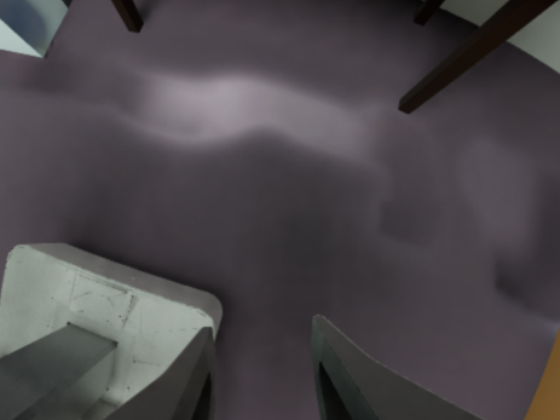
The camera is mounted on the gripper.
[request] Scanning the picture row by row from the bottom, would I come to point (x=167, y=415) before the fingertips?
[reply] Yes.
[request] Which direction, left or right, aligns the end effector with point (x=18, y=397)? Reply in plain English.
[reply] Relative to the gripper, point (x=18, y=397) is on the left.
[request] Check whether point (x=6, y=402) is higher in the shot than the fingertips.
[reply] No.
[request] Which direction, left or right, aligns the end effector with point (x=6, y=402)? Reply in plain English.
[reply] Relative to the gripper, point (x=6, y=402) is on the left.
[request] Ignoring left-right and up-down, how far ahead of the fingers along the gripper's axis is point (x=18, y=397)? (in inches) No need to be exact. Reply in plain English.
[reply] Looking down the gripper's axis, the fingertips are behind point (x=18, y=397) by 6 inches.
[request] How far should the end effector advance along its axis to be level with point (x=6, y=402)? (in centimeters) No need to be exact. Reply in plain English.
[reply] Only counting the approach direction, point (x=6, y=402) is forward of the fingertip plane by 12 centimeters.
